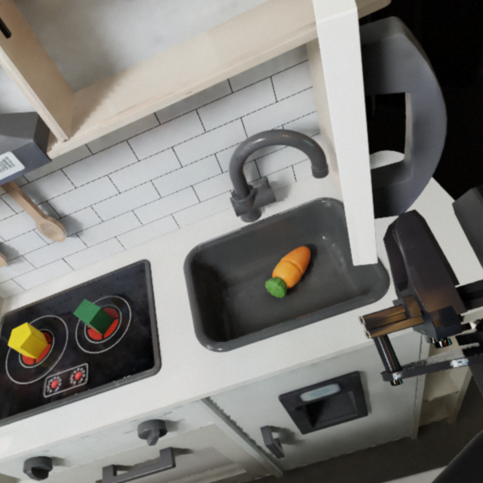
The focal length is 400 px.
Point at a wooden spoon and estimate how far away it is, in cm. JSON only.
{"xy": [48, 224], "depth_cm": 56.7}
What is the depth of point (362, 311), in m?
0.453
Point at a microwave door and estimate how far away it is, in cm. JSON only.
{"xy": [343, 40], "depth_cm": 11.8}
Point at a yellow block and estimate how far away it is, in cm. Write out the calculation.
Position in the image: (33, 339)
Opposite edges: (12, 330), (42, 350)
Span in the image = √((42 - 12)² + (350 - 330)²) = 36 px
Real span ≈ 5.3 cm
Depth = focal length × real span / span in the image = 400 × 5.3 / 36 = 58.9 cm
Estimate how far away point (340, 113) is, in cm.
13.7
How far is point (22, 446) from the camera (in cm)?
50.8
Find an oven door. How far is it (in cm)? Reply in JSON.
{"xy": [151, 467], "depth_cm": 59.9}
